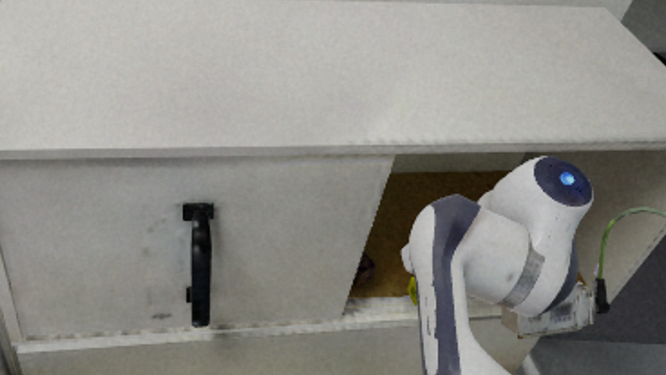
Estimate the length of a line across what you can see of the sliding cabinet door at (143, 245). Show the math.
Real span ~ 49.0 cm
Edges: (1, 248), (365, 242)
Span in pixels = sqrt((365 - 1)**2 + (248 - 242)**2) = 364 px
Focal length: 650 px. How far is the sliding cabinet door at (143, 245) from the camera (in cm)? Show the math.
Depth = focal length * real span / span in pixels = 650 * 49.0 / 364 = 87.5 cm
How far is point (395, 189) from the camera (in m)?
1.291
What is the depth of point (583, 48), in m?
1.011
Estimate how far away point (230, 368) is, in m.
1.082
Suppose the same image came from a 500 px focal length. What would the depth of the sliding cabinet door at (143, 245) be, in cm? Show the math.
Depth = focal length * real span / span in pixels = 500 * 49.0 / 364 = 67.3 cm
